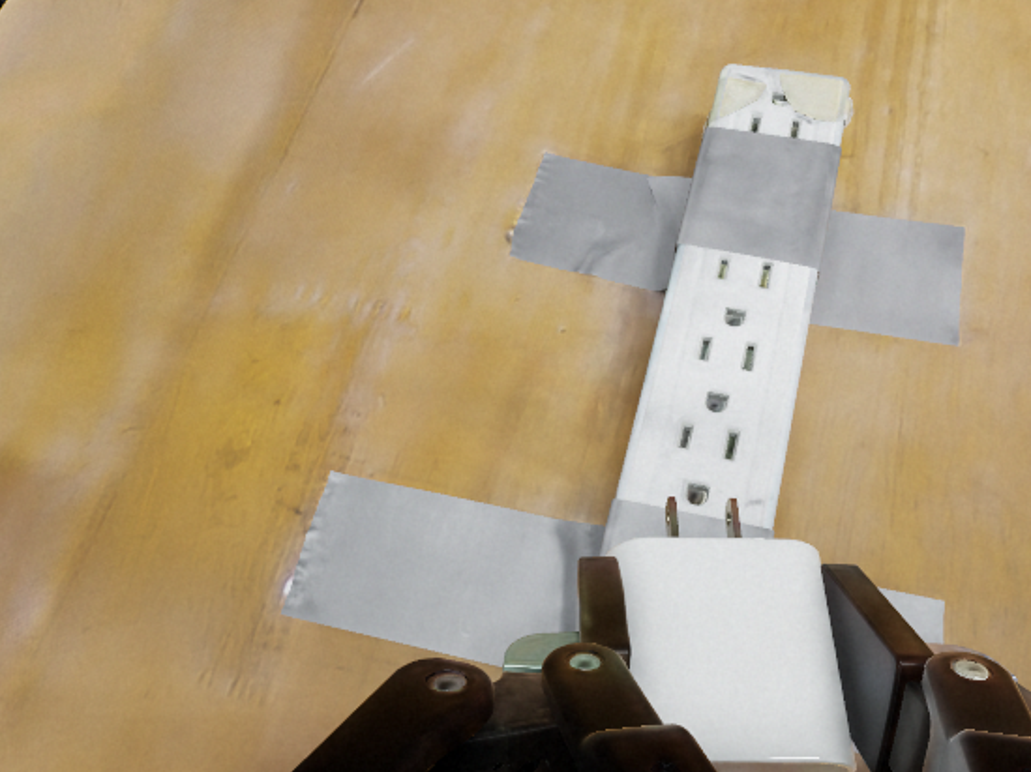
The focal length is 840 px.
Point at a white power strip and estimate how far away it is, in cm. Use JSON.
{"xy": [722, 326], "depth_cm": 24.3}
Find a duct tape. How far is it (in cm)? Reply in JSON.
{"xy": [574, 223], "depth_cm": 29.4}
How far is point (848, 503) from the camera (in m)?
0.250
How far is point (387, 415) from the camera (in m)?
0.271
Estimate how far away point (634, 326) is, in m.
0.277
